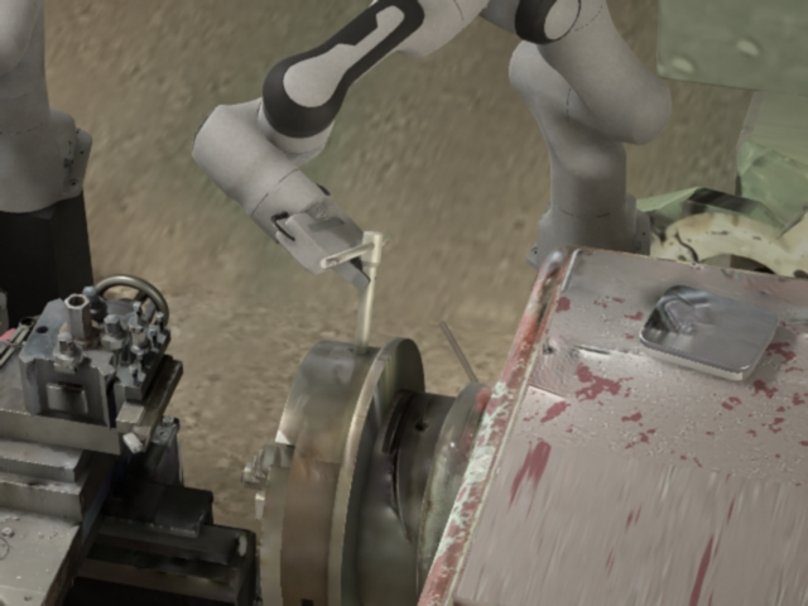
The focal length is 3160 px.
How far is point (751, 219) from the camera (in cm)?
545.8
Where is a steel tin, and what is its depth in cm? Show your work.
Pixel: (668, 333)
Opposite edges: (650, 315), (766, 349)
Apparent size = sqrt((766 - 650)^2 + (349 - 315)^2) = 121 px
Real size: about 15.1 cm
Depth = focal length * real size / apparent size = 3160 * 15.1 / 121 = 394.3 cm
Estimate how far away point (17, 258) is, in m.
4.939
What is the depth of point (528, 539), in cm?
365.5
